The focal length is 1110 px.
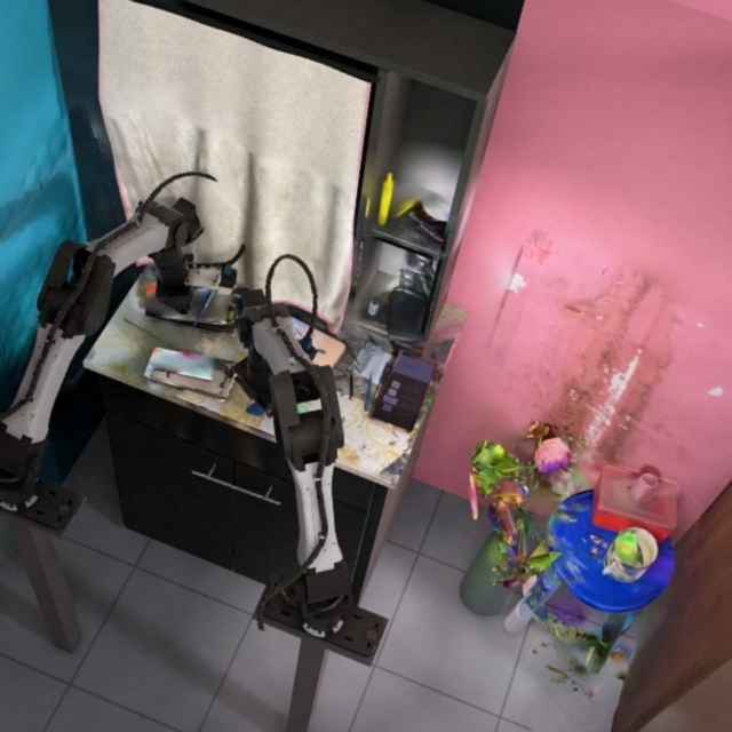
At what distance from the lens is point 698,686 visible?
2.072m

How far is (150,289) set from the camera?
2.152 metres

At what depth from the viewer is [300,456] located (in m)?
1.600

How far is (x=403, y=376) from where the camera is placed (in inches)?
82.50

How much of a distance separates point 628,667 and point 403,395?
0.990m

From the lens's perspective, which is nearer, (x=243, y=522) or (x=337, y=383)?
(x=337, y=383)

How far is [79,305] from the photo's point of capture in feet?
5.650

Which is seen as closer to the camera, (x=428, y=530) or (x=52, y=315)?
(x=52, y=315)

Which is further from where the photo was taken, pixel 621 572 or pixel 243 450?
pixel 621 572

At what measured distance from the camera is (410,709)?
8.132 ft

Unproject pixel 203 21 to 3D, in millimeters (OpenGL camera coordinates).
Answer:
(-243, 513, -1647)

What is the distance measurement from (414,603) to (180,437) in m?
0.787

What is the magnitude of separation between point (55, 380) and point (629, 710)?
1.452m

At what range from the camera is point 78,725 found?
2383 millimetres

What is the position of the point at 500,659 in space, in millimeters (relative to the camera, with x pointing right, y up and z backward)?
(312, -680, -2566)

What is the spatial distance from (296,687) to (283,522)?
349mm

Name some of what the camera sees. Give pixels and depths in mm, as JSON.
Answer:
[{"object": "pink cup", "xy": [642, 490], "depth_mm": 2335}, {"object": "blue round stool", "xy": [604, 588], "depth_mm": 2327}, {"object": "black cabinet", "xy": [248, 451], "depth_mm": 2092}, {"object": "phone component", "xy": [207, 372], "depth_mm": 2047}, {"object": "flowers", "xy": [484, 478], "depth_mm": 2247}, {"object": "translucent pink lid", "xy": [610, 493], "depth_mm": 2368}]

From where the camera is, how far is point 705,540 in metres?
2.352
